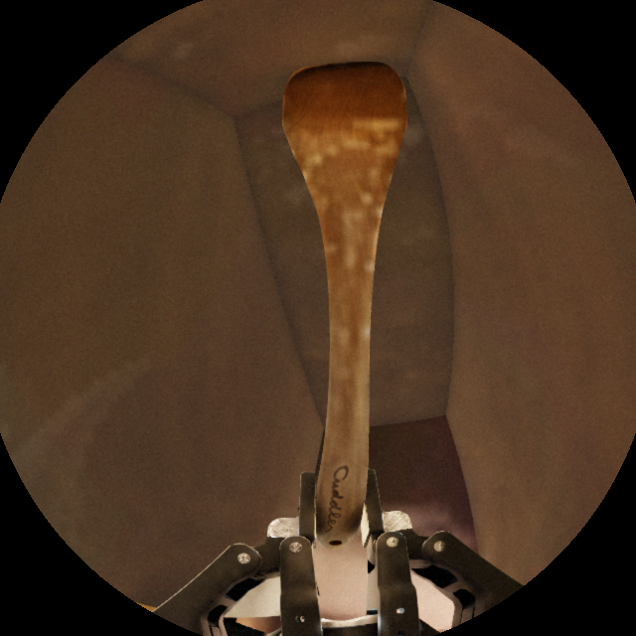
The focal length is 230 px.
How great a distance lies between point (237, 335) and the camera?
0.14m

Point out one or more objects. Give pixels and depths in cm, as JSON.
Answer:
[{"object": "wooden spatula", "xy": [361, 100], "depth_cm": 10.6}]

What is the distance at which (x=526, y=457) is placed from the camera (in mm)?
71

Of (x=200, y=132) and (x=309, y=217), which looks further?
(x=309, y=217)

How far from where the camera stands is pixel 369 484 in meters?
0.09

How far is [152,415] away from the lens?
6.8 cm

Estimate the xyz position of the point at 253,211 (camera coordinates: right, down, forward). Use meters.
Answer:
(-0.055, -0.092, 0.181)

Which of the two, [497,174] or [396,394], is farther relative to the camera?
[396,394]

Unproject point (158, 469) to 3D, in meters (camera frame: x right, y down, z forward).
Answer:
(-0.061, 0.058, 0.061)

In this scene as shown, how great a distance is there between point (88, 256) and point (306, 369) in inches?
8.60

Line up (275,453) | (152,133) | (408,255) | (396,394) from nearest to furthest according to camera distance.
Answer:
(152,133) → (275,453) → (408,255) → (396,394)

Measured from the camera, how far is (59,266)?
38 mm

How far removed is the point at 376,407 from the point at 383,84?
1.009 ft

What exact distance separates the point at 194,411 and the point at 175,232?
85mm

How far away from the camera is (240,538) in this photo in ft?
0.28

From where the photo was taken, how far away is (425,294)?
0.19 metres

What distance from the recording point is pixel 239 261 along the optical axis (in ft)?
0.50
